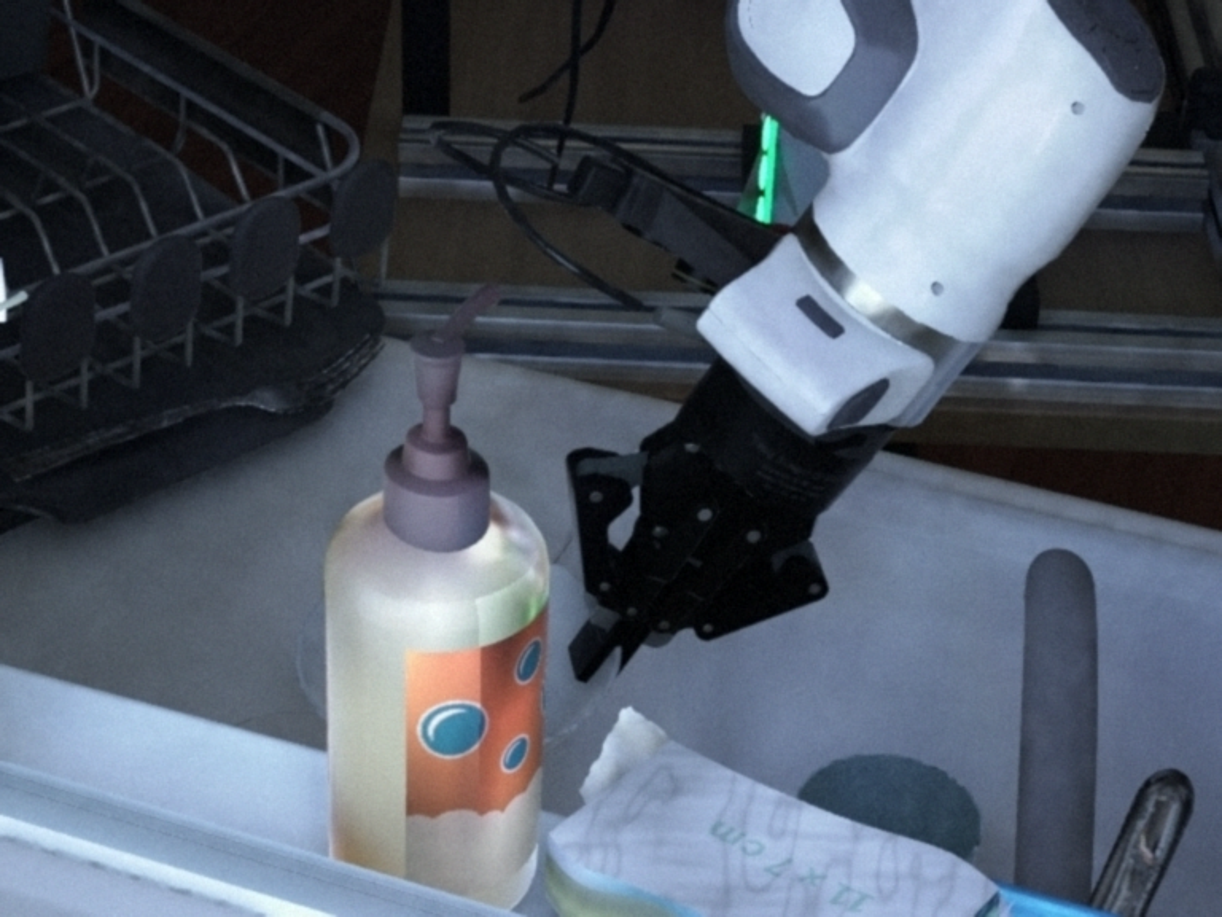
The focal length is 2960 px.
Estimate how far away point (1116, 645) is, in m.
1.431
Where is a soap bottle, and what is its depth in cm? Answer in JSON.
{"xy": [404, 764], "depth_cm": 79.6}
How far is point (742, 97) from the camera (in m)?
2.010
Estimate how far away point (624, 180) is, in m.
1.199
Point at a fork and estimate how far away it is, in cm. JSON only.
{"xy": [64, 454], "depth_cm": 144.3}
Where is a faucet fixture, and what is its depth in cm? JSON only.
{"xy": [1146, 825], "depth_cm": 99.9}
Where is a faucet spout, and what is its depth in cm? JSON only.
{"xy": [1065, 663], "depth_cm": 112.6}
